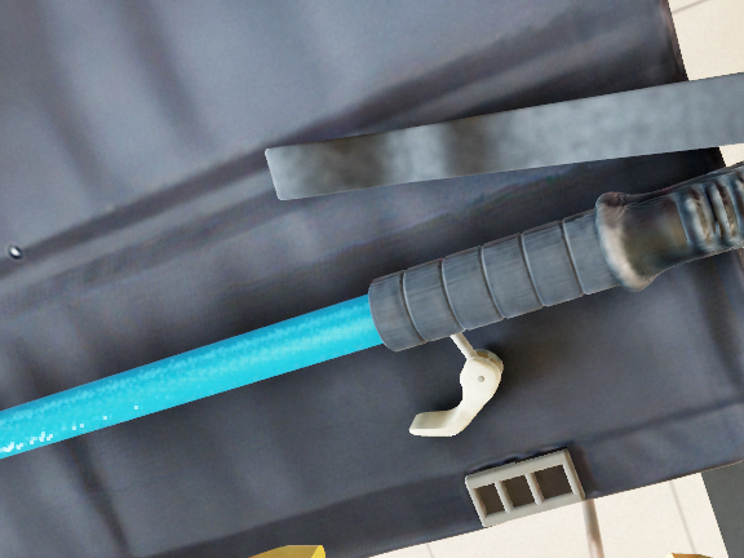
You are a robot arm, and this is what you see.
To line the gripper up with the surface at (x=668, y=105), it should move 1.9 in right and 1.5 in up.
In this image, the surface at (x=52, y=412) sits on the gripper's left.
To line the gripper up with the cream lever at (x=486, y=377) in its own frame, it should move 0.1 in left and 2.0 in down.
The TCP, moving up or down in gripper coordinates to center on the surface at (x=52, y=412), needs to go 2.8 in down.
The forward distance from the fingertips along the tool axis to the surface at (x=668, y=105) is 5.3 in.
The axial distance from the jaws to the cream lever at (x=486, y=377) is 5.1 in.
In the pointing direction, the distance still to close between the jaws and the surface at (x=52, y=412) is 5.2 in.
